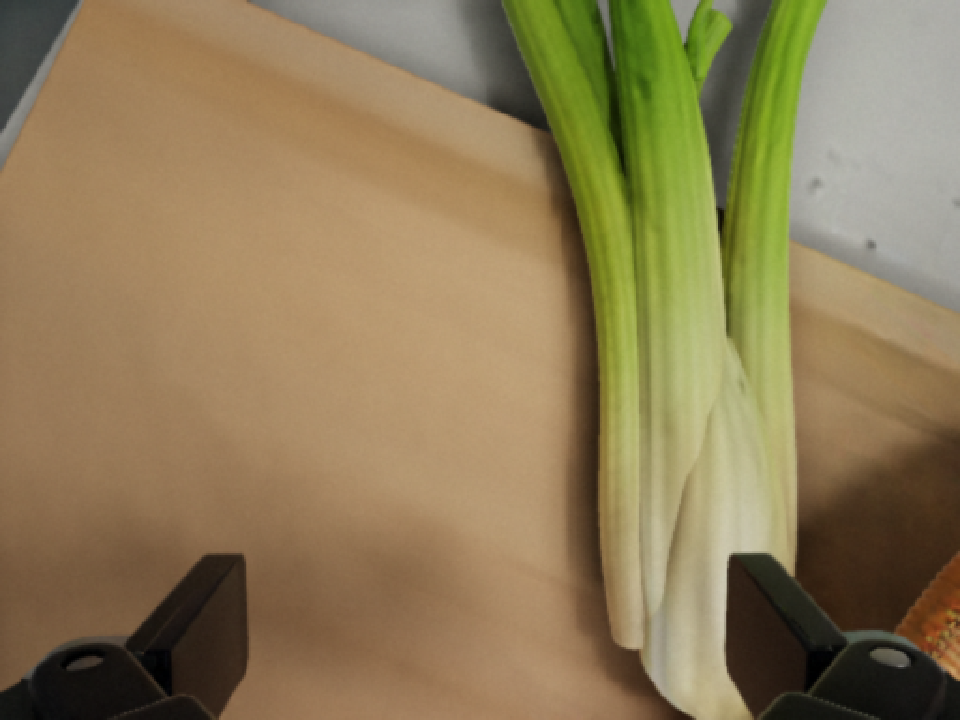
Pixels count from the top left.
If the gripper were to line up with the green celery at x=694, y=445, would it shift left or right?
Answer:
right
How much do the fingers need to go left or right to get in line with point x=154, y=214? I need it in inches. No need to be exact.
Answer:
left by 5 in
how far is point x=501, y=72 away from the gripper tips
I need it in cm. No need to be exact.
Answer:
22 cm
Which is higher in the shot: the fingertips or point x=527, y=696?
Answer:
the fingertips
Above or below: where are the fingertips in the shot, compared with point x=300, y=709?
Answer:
above
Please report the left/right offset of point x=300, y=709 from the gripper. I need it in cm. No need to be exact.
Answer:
left by 6 cm
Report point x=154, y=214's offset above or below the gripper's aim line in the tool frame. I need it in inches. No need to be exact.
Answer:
up by 3 in
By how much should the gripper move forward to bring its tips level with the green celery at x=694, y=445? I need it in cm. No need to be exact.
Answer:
9 cm
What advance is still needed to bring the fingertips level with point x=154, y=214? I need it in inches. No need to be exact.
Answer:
6 in
